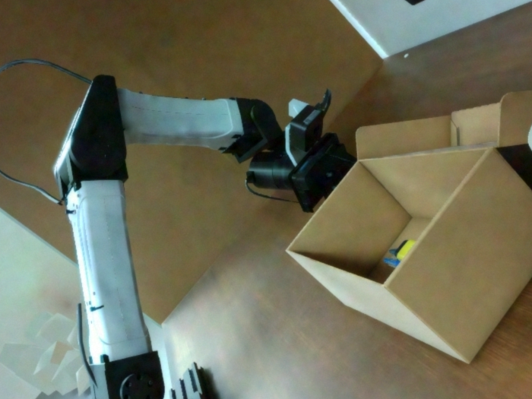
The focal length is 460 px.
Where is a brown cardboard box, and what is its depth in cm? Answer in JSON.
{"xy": [420, 196], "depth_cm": 48.0}
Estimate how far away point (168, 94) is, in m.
0.981
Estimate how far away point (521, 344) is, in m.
0.328
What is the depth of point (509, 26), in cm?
67.7
